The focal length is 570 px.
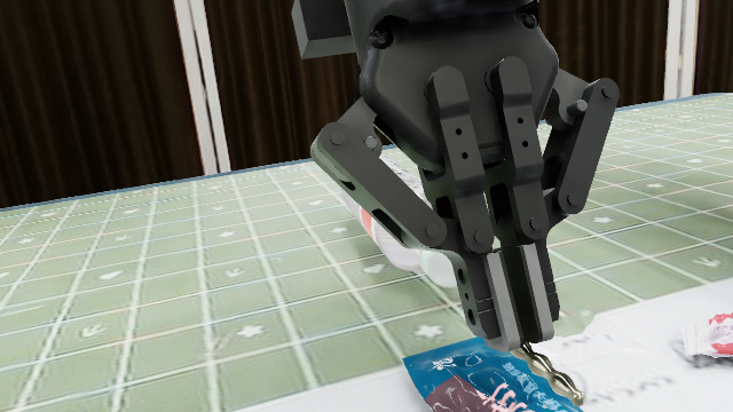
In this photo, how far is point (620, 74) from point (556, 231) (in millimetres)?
959

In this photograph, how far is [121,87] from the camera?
1050 mm

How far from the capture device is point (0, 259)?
1.710ft

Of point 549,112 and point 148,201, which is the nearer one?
point 549,112

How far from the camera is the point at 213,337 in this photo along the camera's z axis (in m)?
0.339

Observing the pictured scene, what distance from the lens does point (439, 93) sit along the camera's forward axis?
20.5 centimetres

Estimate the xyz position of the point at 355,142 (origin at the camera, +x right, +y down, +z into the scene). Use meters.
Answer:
(-0.004, -0.023, 0.204)

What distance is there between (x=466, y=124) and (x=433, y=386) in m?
0.116

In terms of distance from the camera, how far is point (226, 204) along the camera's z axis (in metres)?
0.625

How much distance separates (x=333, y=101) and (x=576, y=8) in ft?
1.877

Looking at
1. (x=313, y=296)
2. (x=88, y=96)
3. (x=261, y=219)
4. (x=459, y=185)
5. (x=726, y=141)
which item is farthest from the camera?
(x=88, y=96)

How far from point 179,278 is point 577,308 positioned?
0.283 metres

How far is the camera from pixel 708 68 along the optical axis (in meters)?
1.184

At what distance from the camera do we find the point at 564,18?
50.10 inches

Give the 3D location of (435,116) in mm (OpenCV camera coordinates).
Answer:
(25, -33, 210)

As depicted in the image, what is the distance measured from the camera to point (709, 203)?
473 mm

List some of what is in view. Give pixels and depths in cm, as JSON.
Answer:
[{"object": "red packaged snack", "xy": [706, 337], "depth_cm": 26.9}]

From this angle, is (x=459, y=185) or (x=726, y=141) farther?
(x=726, y=141)
